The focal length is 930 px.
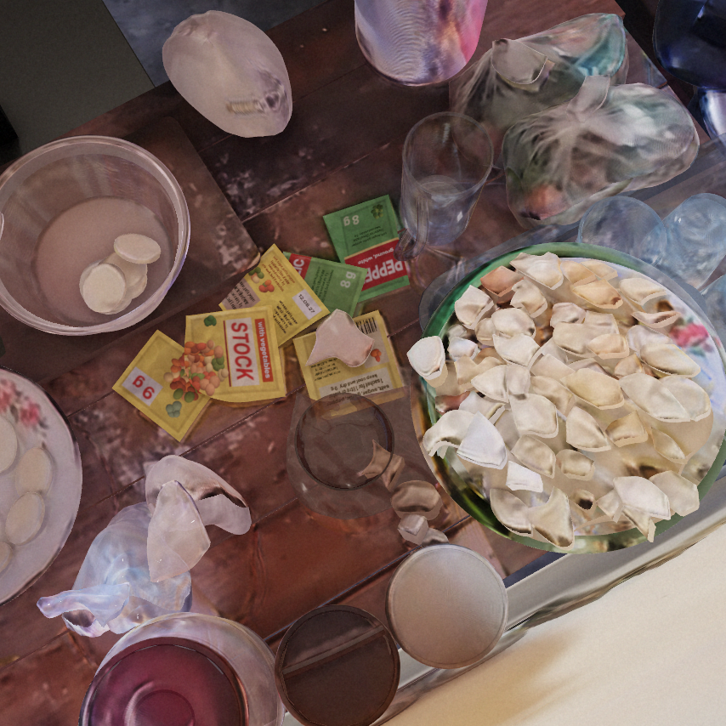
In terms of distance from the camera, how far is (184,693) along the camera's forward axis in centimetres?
57.3

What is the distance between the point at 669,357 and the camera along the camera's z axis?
0.715 metres

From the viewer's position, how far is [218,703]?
22.56 inches

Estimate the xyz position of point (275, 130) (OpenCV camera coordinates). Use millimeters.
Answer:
(-82, -219, 876)

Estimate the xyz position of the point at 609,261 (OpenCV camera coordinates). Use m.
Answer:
(0.201, -0.083, 0.765)

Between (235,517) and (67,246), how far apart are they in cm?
29.3

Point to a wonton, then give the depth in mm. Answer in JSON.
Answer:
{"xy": [488, 438], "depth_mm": 663}

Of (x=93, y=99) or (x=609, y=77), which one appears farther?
(x=93, y=99)

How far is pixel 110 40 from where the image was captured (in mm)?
1521

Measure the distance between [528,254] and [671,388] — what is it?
154mm

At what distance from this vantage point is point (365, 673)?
65.1 centimetres

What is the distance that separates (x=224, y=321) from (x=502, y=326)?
0.873ft

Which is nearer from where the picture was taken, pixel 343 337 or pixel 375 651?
pixel 375 651

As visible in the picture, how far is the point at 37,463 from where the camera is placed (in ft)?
2.589

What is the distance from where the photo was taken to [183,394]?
0.829 meters

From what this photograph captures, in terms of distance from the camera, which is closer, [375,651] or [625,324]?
[375,651]

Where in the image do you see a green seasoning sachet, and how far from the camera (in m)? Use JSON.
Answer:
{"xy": [361, 237], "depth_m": 0.872}

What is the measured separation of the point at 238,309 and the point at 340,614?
31.0 centimetres

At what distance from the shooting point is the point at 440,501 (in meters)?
0.797
